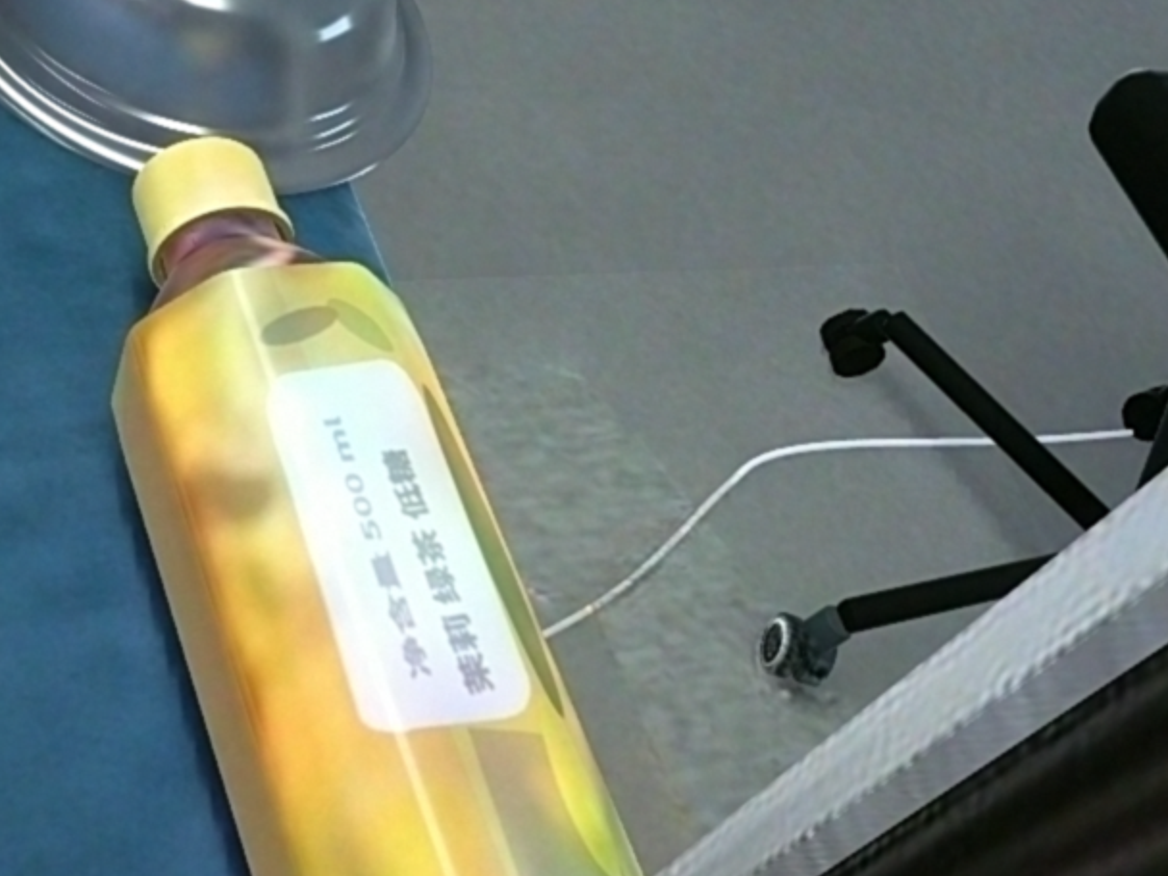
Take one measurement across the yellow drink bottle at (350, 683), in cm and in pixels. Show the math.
True span ~ 6.3 cm
Opposite edges: (211, 740), (532, 611)
Apparent span = sqrt((532 - 211)**2 + (740 - 611)**2) = 346 px
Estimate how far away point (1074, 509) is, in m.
1.391
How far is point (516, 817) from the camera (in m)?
0.246
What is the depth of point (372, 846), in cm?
24.2
